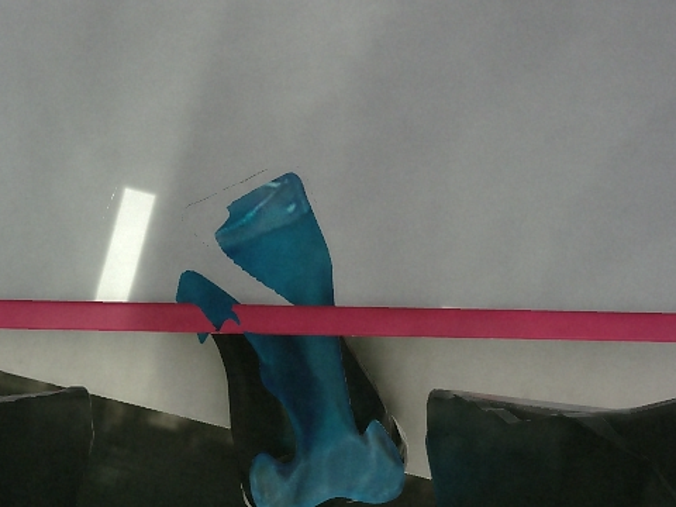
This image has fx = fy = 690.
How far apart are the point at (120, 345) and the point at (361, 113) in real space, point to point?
7.5 cm

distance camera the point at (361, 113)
13.9 cm

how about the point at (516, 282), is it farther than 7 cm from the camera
Yes

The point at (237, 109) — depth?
13.8 cm

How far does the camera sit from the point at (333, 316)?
13.7 cm

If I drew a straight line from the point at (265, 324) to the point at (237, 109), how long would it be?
4.3 cm

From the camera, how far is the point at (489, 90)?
14.0 cm

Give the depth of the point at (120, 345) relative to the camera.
15.5 cm

